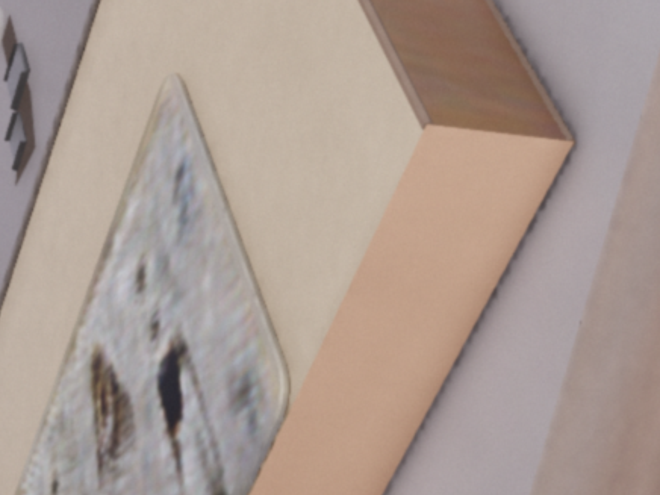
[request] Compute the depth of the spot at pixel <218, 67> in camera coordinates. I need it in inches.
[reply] 8.1 in.
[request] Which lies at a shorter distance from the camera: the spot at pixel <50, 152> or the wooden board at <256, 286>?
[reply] That would be the wooden board at <256, 286>.
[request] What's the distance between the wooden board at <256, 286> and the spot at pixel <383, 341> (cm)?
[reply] ~1.8 cm
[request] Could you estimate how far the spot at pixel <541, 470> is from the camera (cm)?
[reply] Approximately 16.9 cm.
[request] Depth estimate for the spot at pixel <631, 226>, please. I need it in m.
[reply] Close to 0.163 m.
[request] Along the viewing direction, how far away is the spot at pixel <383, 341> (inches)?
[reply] 7.0 in.
